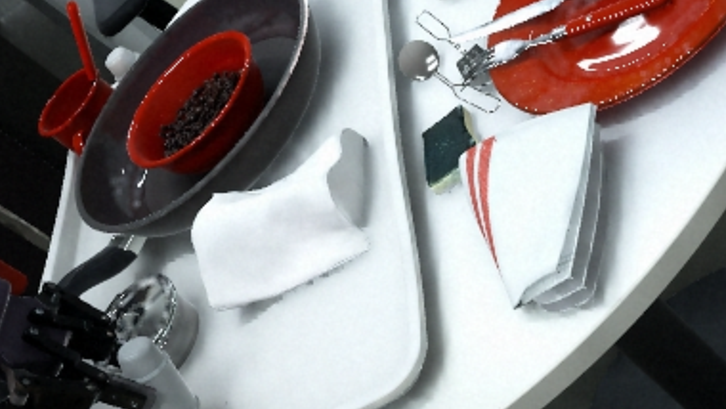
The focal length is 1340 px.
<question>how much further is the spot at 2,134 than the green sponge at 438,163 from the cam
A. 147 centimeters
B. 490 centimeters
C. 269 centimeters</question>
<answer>A.</answer>
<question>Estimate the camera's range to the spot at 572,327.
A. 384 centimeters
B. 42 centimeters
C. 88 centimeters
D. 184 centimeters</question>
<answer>C.</answer>
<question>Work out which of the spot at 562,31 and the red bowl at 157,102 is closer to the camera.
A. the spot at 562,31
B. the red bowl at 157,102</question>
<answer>A.</answer>
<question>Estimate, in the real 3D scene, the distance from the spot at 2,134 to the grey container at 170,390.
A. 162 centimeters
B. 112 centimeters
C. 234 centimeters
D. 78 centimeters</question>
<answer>A.</answer>
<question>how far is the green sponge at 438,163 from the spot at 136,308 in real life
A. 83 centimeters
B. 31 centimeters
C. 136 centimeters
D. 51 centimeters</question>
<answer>B.</answer>
